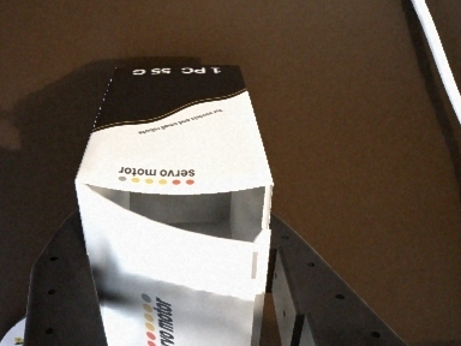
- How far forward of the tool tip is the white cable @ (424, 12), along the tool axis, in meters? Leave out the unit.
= 0.05
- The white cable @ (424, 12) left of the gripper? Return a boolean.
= False
